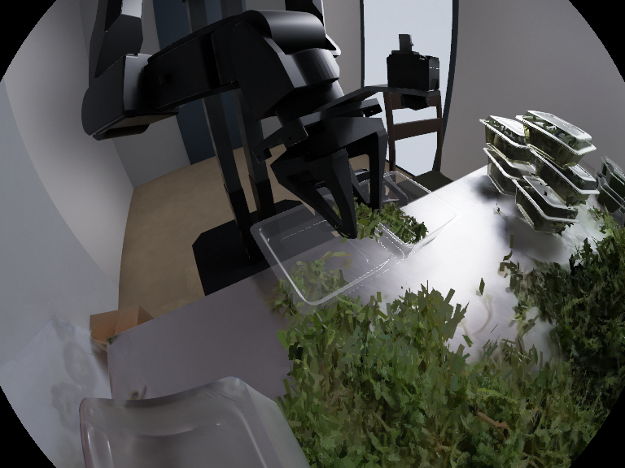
[request] Which has more distance from the camera: the spot at pixel (281, 467) or the spot at pixel (255, 164)?
[reply] spot at pixel (255, 164)
[request] Camera-to-spot at pixel (434, 413) range (cm)?
[reply] 13.5
[request] Determine whether the spot at pixel (391, 134) is located at a distance greater than 200 centimeters from the camera. Return a boolean.
[reply] False
[request] Determine whether the spot at pixel (207, 266) is positioned farther from the camera than the spot at pixel (452, 459). Return a boolean.
[reply] True
